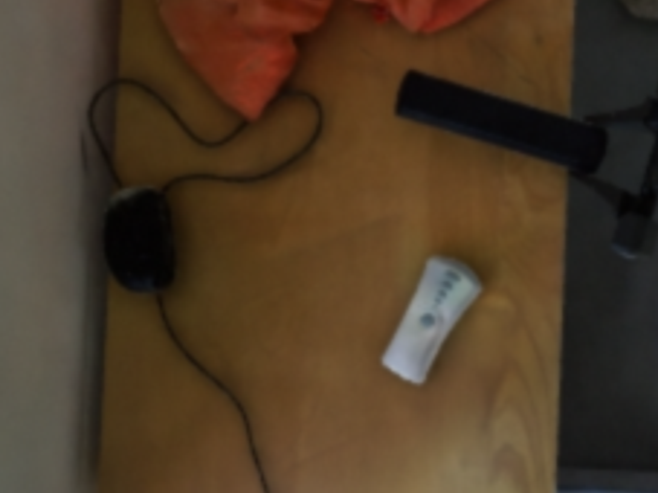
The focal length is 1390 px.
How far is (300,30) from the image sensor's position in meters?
1.441

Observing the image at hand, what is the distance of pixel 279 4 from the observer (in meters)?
1.404

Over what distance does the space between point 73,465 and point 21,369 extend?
0.593 feet

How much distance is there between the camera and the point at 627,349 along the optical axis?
161.4cm

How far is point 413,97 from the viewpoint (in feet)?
4.460

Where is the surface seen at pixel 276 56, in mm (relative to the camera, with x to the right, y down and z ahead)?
(-53, -195, 1445)

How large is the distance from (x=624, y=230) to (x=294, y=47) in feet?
1.312

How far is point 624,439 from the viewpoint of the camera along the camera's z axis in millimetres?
1611

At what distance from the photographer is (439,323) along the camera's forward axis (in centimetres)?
139.1

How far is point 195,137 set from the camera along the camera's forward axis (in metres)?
1.475

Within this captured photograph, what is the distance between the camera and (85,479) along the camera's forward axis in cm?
152.0

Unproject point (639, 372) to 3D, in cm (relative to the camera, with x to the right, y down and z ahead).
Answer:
(36.4, 14.8, 161.0)
